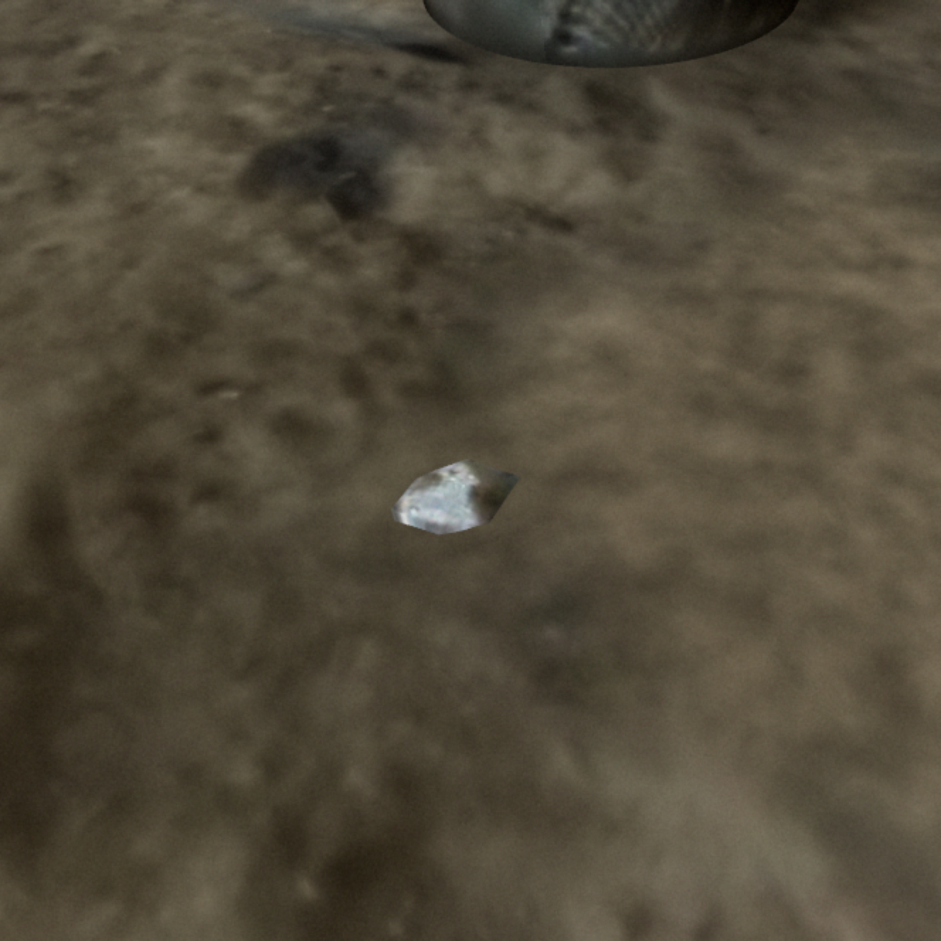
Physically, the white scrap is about 4.3 cm in length.
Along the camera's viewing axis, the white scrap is 27.6 cm out.
